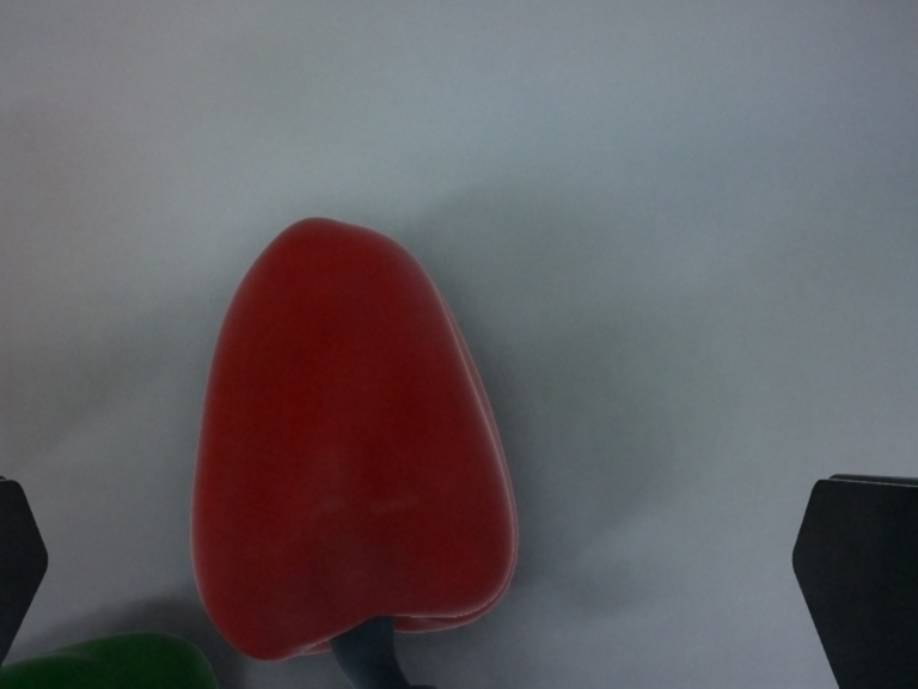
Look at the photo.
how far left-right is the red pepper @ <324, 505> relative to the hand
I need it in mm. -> For the red pepper @ <324, 505>: 18 mm left.
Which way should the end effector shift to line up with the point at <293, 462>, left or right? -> Left!
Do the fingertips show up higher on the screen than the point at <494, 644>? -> Yes.
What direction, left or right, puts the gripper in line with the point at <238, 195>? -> Pretty sure it's left.
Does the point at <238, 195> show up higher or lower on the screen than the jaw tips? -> In the image, the point at <238, 195> appears higher than the jaw tips.
